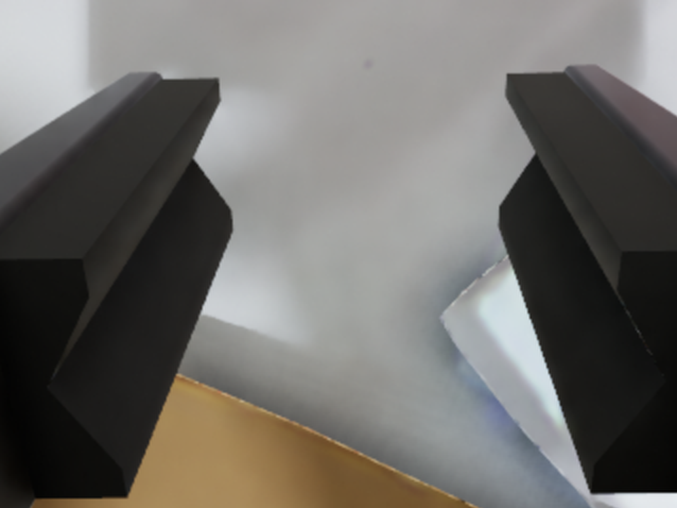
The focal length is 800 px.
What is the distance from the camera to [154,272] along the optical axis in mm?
84

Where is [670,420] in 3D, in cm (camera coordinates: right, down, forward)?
(2.5, 1.3, 6.0)

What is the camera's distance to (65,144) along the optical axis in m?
0.077

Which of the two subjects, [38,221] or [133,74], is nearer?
[38,221]

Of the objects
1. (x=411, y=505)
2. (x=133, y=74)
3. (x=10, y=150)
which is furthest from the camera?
(x=411, y=505)

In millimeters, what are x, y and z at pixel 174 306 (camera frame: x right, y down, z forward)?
(-17, 6, 85)

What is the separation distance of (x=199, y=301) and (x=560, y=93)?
48mm

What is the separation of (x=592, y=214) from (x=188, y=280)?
0.047m

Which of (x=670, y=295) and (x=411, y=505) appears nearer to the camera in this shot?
(x=670, y=295)

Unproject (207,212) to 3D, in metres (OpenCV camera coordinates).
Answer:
(-0.017, -0.005, 0.104)

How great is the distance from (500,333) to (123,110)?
9.3 cm

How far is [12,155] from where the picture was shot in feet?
0.244

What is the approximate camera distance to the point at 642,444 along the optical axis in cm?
6.1

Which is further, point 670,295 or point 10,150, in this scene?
point 10,150

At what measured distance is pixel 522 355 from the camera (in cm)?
15.6

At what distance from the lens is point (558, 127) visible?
8.1cm

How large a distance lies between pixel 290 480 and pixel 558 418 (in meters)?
0.053

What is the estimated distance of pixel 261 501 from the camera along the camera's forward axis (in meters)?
0.145

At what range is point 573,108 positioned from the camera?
0.087 m

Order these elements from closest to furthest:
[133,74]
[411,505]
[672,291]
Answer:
[672,291] → [133,74] → [411,505]

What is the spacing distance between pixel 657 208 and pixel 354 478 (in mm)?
97

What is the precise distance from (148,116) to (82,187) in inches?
0.87

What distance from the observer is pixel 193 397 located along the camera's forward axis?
0.150 m
